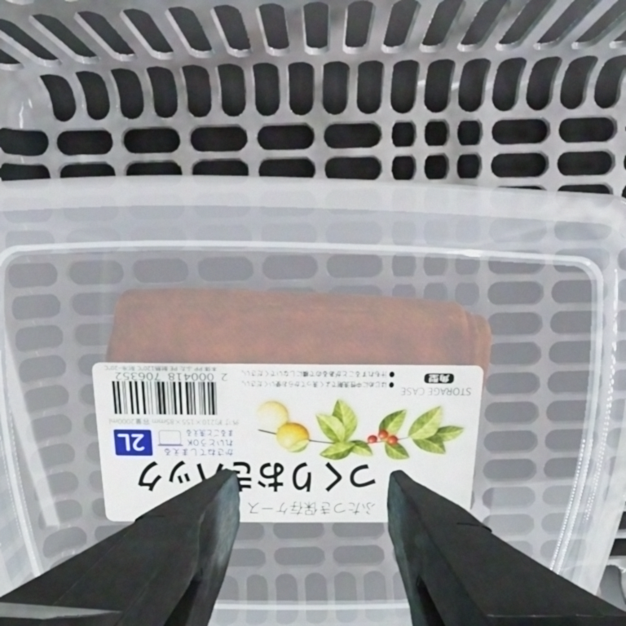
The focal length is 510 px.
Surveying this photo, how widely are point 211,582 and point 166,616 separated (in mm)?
23

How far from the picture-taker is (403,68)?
230mm

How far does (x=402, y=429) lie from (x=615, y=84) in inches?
7.54

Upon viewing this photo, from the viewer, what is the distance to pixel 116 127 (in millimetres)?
223

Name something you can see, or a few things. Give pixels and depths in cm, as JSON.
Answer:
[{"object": "grey shopping basket", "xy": [33, 101], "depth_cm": 21.9}]

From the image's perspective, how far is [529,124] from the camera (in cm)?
23.4

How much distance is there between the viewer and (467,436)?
0.16 meters

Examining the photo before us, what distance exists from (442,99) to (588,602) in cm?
21.2

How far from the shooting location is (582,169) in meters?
0.24

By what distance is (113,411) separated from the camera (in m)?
0.15

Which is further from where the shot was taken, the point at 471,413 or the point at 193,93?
the point at 193,93

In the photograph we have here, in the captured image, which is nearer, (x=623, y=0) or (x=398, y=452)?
(x=398, y=452)

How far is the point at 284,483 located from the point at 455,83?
0.579 feet

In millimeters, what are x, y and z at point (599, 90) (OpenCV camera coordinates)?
(129, -100, 232)

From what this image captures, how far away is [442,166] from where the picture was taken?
23.6 cm

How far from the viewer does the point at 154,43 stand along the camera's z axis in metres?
0.23

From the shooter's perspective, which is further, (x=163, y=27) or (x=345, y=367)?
(x=163, y=27)

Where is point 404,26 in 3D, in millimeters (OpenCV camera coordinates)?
(41, -127, 227)
